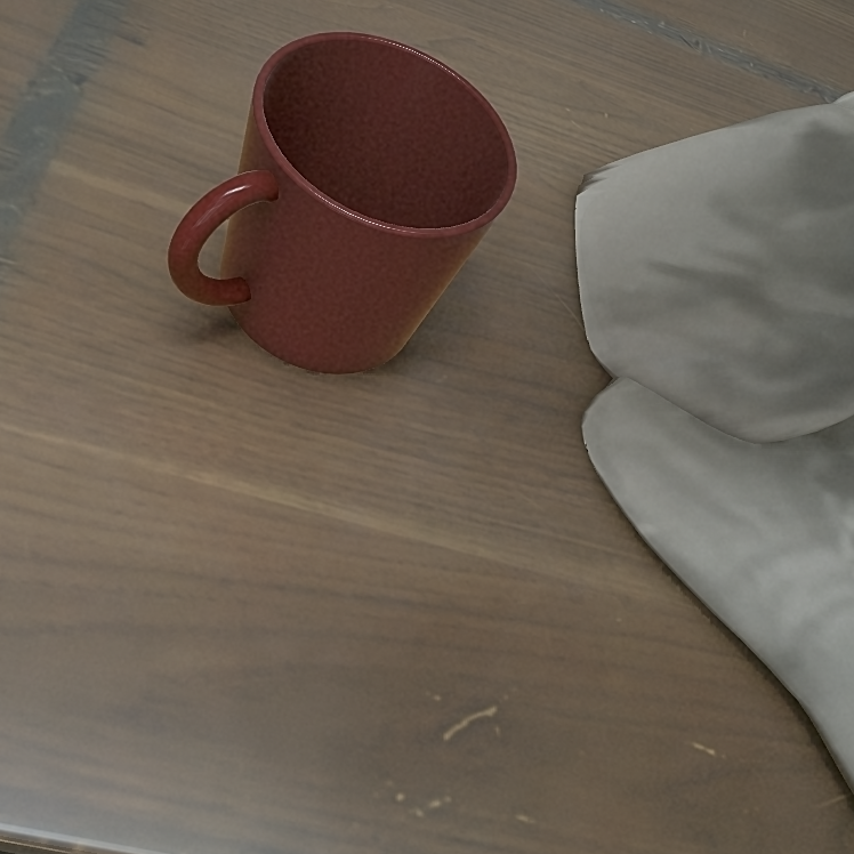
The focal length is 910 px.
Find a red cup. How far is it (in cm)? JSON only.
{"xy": [368, 139], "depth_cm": 32.7}
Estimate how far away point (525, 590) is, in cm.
30.6
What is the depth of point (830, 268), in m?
0.322
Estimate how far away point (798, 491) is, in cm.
32.8
